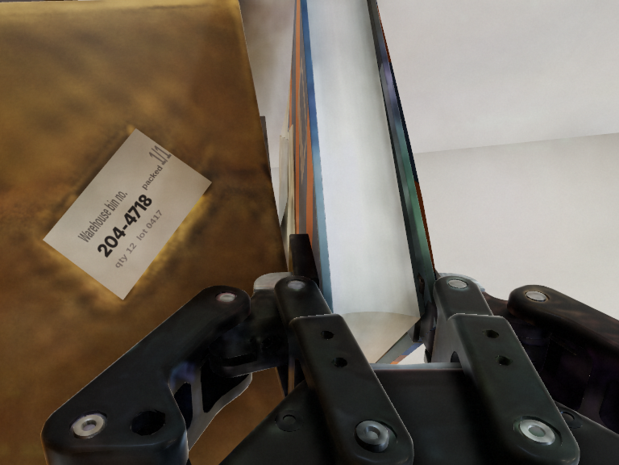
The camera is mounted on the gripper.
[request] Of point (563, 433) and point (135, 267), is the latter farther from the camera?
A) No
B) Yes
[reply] B) Yes
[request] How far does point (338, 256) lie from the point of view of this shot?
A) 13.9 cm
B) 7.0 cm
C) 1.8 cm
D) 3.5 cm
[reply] A) 13.9 cm
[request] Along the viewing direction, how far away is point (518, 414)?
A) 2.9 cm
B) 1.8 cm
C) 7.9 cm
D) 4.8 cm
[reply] C) 7.9 cm
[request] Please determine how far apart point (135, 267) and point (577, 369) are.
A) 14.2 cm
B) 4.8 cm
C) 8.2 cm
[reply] A) 14.2 cm
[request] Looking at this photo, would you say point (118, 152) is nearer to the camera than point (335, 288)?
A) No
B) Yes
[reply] A) No
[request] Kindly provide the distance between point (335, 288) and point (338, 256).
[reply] 1.0 cm
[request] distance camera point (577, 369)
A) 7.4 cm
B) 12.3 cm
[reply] B) 12.3 cm
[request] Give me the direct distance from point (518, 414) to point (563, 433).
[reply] 0.6 cm
